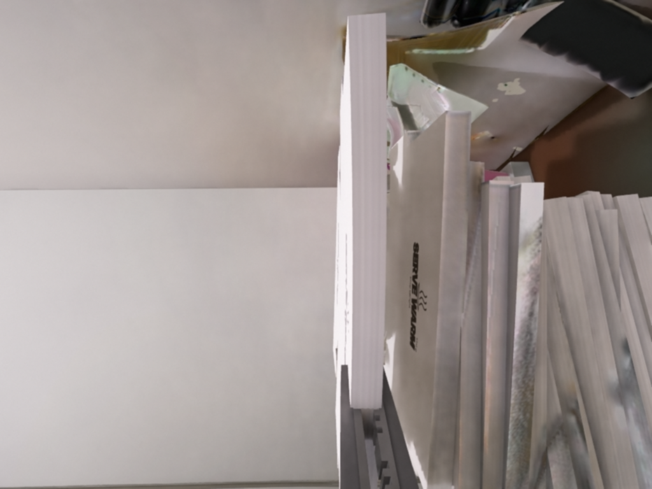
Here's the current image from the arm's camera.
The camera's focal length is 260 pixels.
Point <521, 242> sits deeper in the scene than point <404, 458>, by 4.2 cm.
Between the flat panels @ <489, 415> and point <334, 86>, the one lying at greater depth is point <334, 86>.
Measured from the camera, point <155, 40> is 34.3 cm away.
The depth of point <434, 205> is 15.0 cm.
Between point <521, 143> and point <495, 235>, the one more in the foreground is point <495, 235>.
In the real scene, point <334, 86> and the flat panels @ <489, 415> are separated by 43.8 cm, point to point.
